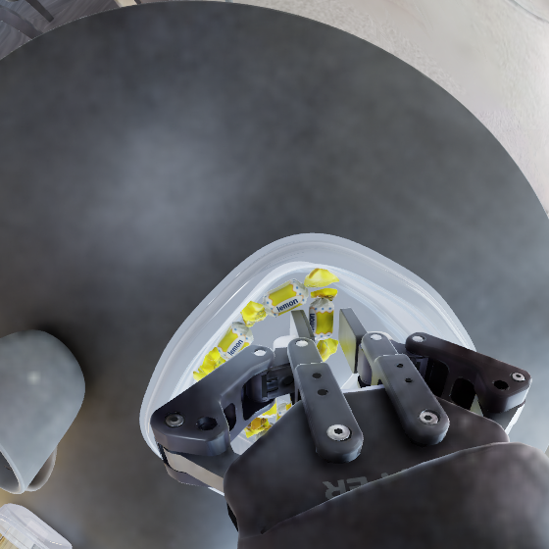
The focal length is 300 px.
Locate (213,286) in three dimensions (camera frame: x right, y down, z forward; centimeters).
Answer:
(-3.7, 0.8, 17.8)

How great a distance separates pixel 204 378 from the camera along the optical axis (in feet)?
0.320

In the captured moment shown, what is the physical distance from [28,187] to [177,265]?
0.433 feet

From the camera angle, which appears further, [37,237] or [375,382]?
[37,237]

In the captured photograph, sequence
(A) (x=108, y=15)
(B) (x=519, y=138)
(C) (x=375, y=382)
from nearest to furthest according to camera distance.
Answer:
(C) (x=375, y=382) < (A) (x=108, y=15) < (B) (x=519, y=138)

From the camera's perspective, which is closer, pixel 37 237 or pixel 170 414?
pixel 170 414

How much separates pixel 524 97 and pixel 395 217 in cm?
135.4

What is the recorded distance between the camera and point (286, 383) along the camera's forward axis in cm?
12.0

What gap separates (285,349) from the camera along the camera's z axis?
0.130 meters

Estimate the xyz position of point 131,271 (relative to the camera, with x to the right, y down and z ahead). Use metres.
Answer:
(-0.090, -0.001, 0.175)

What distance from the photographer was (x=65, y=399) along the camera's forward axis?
15.4 centimetres

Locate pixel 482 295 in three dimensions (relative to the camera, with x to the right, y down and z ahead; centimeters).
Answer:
(15.3, 1.8, 18.4)

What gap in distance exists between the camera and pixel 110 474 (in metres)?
0.225

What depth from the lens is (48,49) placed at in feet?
0.433

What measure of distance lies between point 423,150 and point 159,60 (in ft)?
0.573

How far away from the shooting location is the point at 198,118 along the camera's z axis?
0.153 meters

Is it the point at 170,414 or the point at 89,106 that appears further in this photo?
the point at 89,106

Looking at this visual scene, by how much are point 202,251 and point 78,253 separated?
0.089m

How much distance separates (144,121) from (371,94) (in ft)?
0.455

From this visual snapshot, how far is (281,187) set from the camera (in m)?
0.164

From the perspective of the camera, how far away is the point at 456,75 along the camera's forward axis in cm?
78.2

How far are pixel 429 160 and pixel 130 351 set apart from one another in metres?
0.235

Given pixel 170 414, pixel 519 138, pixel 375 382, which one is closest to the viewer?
pixel 170 414
